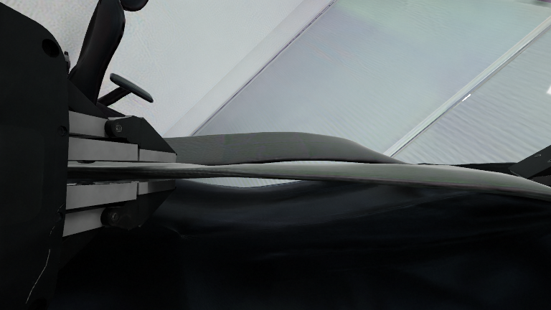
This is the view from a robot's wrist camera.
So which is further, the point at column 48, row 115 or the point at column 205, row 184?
The point at column 205, row 184.
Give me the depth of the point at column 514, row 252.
0.099 m.
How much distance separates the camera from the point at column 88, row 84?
0.867 m.
